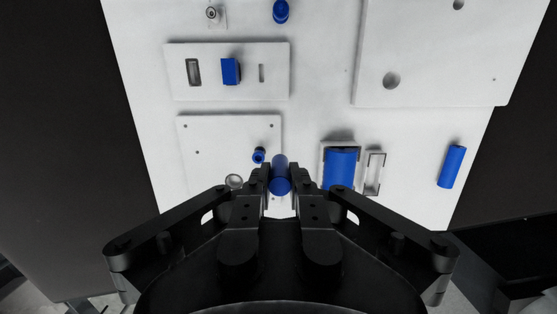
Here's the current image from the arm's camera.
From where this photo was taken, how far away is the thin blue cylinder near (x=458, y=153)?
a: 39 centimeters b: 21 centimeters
b
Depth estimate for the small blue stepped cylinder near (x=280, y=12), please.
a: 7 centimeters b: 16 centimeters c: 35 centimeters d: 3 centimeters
b
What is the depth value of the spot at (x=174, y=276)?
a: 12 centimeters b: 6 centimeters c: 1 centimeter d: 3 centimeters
b
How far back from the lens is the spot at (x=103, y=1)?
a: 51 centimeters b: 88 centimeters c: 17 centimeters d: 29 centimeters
c
